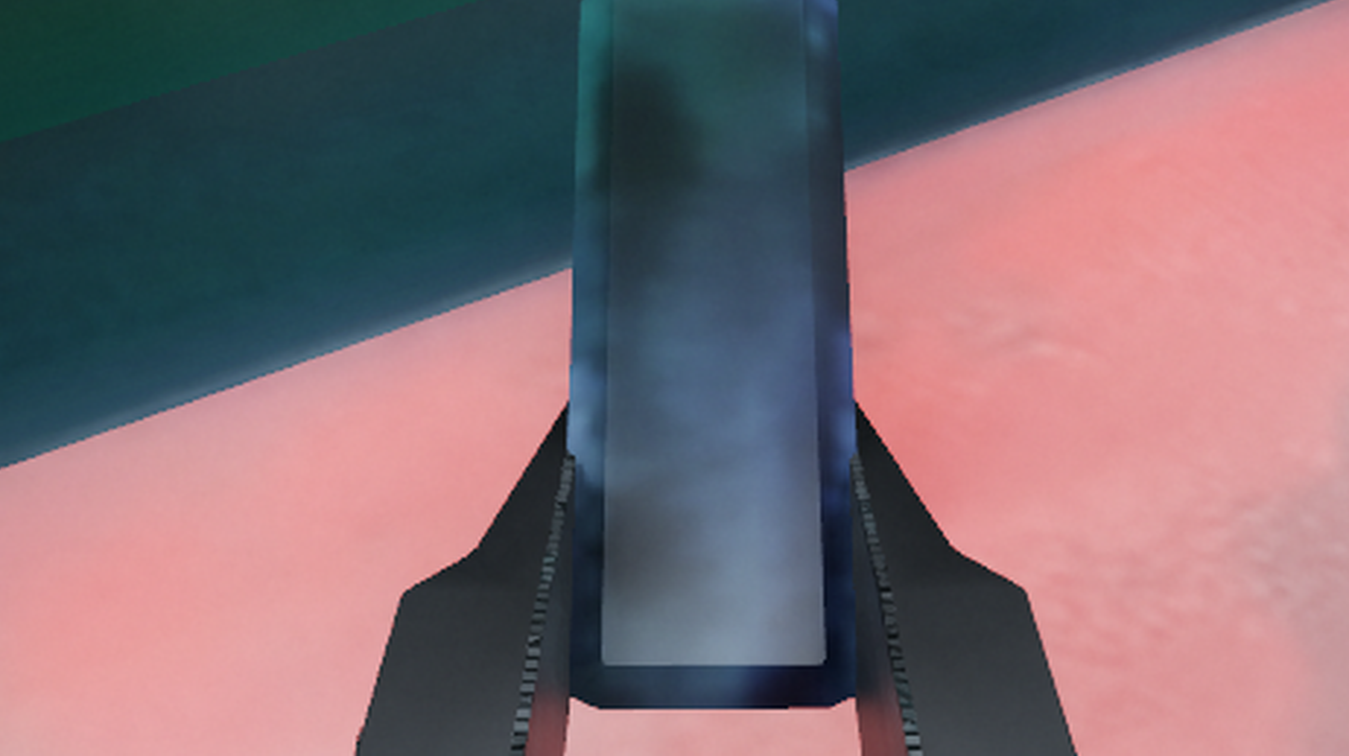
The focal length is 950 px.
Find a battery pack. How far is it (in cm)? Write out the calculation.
Pixel: (705, 275)
Edges: (569, 341), (852, 341)
Apparent size = 852 - 569 = 283 px
Actual size ~ 3.1 cm
Depth = focal length * actual size / apparent size = 950 * 3.1 / 283 = 10.4 cm
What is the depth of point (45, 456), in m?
0.18
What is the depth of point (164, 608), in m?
0.17
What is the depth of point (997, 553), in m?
0.18
